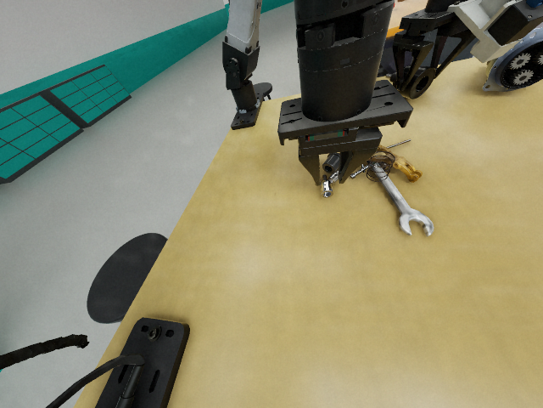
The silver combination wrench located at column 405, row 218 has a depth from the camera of 19 cm.
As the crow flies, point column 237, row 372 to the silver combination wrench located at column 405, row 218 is 24 cm.
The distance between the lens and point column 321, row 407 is 12 cm.
